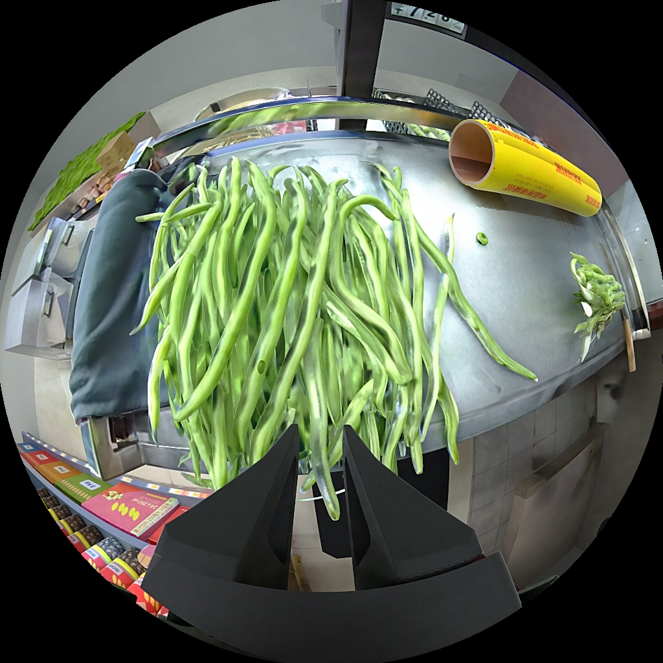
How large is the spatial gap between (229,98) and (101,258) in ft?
3.20

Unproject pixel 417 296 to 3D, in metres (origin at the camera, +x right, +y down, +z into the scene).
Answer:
(0.068, -0.027, 0.173)

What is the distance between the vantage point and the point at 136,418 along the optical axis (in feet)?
0.52

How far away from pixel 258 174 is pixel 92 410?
0.22 metres

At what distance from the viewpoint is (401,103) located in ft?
0.58

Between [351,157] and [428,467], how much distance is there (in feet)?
3.48

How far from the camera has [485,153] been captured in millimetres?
200

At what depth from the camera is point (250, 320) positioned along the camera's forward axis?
0.450ft

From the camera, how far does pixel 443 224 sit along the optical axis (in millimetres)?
203

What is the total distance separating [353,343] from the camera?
0.507 ft

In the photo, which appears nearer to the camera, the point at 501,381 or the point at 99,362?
the point at 99,362

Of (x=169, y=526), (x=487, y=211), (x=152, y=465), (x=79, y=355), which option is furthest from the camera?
(x=487, y=211)

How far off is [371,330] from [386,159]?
0.22 metres

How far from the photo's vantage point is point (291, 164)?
21.6 cm

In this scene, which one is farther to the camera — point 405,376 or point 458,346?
point 458,346

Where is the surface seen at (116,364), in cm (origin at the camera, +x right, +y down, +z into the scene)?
(-18.2, 2.8, 13.4)

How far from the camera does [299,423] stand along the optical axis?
144 millimetres
